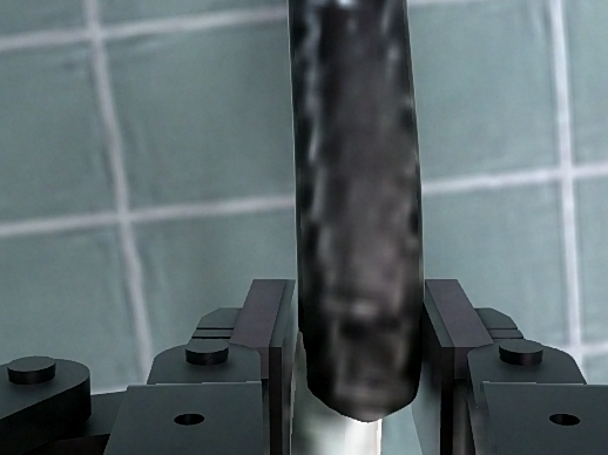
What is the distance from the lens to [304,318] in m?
0.137

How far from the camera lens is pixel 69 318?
0.699ft

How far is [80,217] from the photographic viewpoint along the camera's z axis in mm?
209

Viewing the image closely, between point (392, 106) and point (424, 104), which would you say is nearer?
point (392, 106)

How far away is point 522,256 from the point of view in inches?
8.13

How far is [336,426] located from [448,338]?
0.024 m

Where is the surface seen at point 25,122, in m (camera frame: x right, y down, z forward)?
(-0.058, -0.022, 0.205)

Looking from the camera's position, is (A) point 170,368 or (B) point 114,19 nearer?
(A) point 170,368

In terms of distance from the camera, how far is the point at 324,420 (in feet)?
0.445

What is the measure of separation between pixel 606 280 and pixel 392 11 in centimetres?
9.5

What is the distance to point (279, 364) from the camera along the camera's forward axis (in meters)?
0.118

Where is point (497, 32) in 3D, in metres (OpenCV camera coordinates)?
(0.040, -0.040, 0.198)

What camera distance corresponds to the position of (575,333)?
209 millimetres

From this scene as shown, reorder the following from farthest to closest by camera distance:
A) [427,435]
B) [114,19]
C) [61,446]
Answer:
[114,19], [427,435], [61,446]

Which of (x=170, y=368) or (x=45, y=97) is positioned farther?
(x=45, y=97)

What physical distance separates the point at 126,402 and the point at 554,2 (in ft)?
0.471

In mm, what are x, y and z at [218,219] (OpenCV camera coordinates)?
(-18, -2, 207)

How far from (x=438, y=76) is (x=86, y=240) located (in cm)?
8.2

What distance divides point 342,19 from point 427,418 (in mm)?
57

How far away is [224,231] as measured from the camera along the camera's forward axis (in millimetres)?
208

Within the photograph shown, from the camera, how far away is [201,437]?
0.077 m

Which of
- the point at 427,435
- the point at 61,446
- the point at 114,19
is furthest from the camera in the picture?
the point at 114,19
